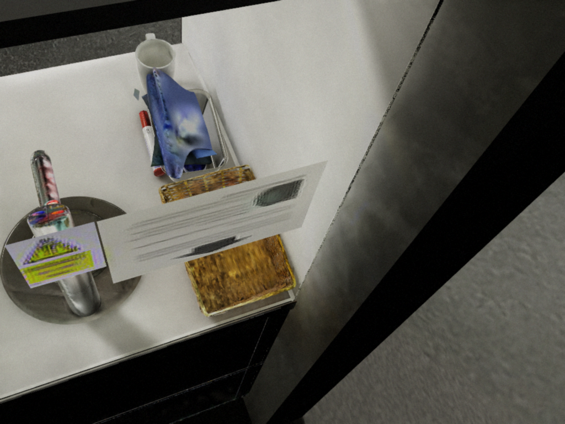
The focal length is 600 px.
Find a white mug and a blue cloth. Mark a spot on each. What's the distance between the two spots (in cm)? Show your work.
White mug: at (154, 53), depth ≈ 108.8 cm
Blue cloth: at (179, 121), depth ≈ 103.4 cm
Gap across the image ≈ 14.3 cm
Depth gap = 108.8 - 103.4 = 5.4 cm
Straight-line distance = sqrt(gap across the image^2 + depth gap^2) = sqrt(14.3^2 + 5.4^2) = 15.3 cm
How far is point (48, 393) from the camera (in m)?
0.911
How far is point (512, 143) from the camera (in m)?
0.439
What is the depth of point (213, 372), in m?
1.235
